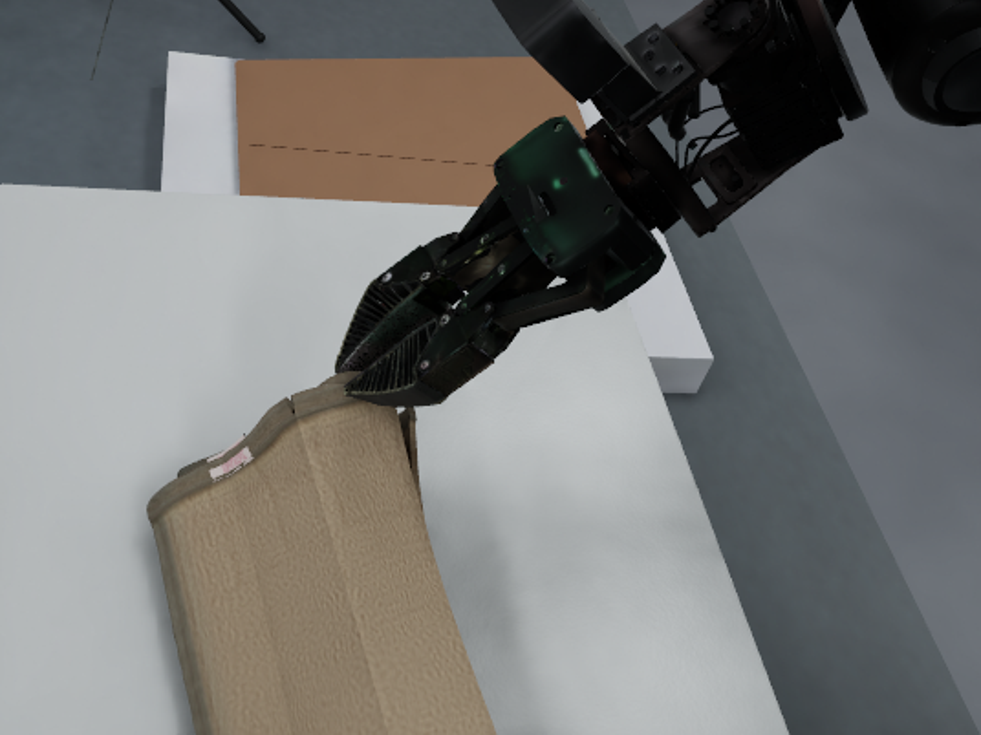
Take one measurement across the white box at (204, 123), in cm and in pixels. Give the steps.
True size ≈ 11.9 cm
Opposite edges: (165, 121), (237, 125)
Size in pixels = sqrt((237 - 165)^2 + (125 - 121)^2) = 72 px
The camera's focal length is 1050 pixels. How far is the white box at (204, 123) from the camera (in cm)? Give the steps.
Depth = focal length * true size / size in pixels = 1050 * 11.9 / 72 = 173.5 cm
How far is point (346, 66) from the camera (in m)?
2.042
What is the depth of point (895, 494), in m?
1.767
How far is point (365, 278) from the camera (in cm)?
72.2
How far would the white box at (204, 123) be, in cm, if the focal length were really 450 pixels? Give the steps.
Depth = focal length * true size / size in pixels = 450 * 11.9 / 72 = 74.4 cm
